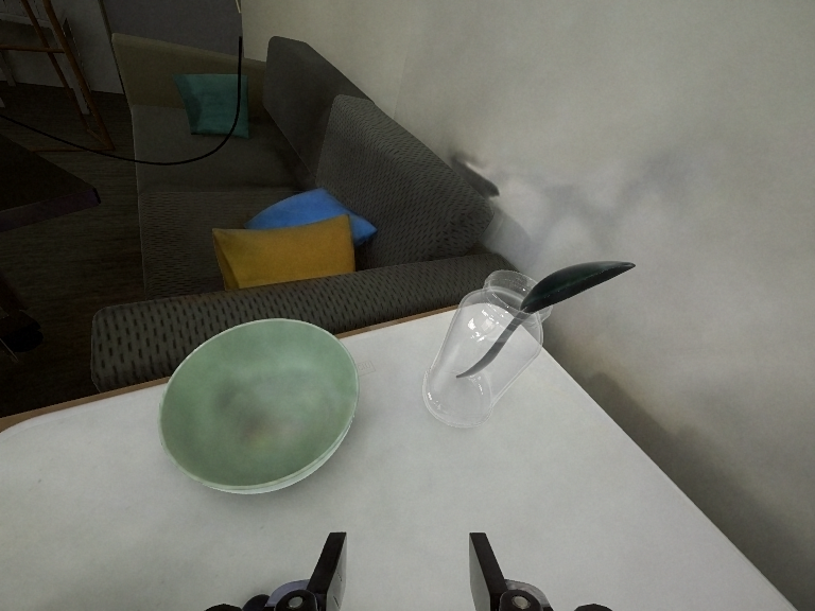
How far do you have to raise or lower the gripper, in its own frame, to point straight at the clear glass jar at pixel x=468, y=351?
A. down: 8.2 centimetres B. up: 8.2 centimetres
B
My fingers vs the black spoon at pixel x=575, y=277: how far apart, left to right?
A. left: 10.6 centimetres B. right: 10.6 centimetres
B
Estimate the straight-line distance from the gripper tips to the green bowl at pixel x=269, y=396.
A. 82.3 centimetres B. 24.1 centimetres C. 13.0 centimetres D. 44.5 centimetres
B
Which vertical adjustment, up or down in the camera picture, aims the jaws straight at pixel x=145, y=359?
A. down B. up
B
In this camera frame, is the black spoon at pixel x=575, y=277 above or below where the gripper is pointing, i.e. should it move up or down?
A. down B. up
B
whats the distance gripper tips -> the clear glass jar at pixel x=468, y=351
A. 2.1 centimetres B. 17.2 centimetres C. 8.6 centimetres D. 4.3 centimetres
B
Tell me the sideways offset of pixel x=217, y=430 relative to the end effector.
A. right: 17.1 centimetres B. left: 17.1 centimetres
B
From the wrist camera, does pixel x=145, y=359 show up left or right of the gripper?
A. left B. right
A
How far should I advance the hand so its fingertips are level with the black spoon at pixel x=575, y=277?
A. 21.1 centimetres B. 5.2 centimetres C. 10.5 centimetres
B
